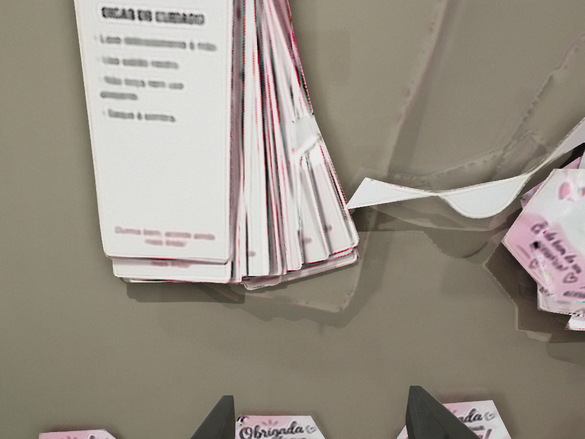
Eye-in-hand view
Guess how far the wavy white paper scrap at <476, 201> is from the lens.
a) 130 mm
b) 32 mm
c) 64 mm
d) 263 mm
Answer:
a
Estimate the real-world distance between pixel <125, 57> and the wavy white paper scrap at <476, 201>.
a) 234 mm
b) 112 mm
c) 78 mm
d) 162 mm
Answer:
b
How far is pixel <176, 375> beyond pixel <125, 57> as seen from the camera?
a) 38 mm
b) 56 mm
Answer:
b
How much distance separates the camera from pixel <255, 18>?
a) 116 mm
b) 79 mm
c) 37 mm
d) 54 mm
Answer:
a
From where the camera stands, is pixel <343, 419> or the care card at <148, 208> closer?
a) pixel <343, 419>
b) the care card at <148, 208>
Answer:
b
